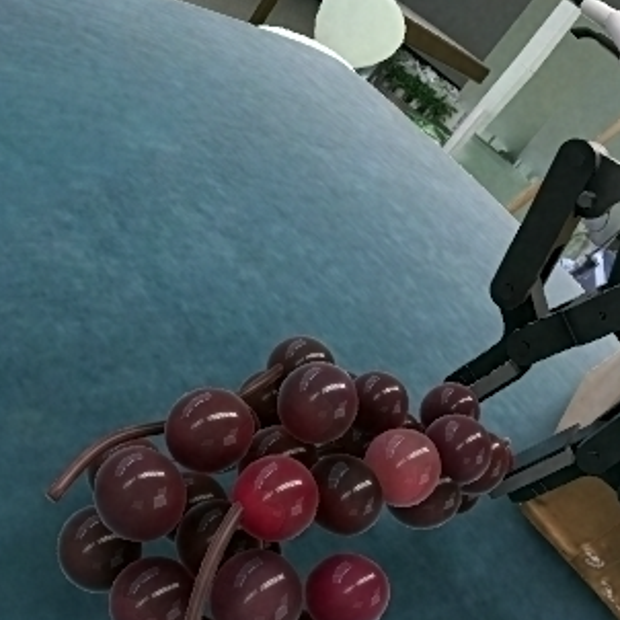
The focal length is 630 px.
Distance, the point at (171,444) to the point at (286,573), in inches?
1.4
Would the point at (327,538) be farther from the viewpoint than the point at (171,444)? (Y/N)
Y
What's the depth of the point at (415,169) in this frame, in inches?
24.8
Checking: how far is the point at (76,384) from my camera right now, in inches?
7.7
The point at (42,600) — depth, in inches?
5.4
